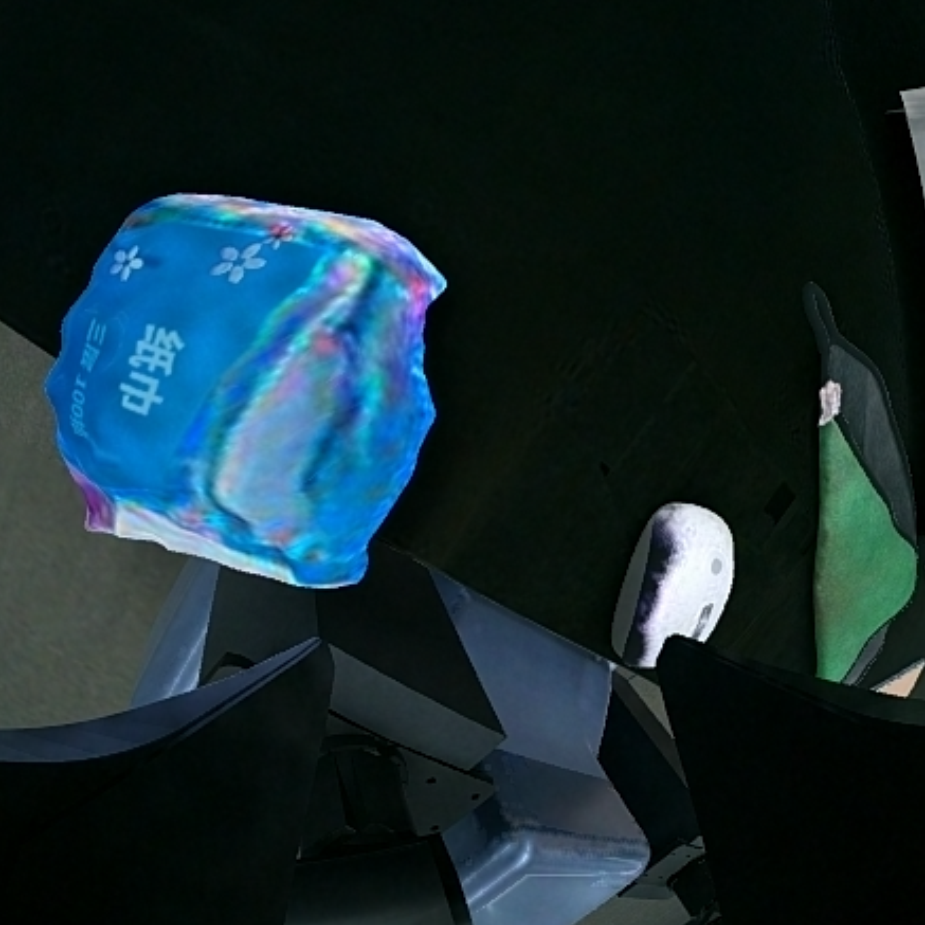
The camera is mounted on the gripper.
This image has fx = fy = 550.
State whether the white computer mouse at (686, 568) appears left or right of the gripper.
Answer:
Right
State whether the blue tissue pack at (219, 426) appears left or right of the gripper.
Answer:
Left
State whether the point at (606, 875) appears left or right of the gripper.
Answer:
Right
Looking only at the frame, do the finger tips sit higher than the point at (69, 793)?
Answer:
Yes
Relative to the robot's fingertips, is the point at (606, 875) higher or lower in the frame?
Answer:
Lower
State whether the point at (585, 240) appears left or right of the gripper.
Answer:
Right
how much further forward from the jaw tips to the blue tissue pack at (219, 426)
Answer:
6.4 centimetres
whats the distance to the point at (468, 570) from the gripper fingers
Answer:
13.8 centimetres
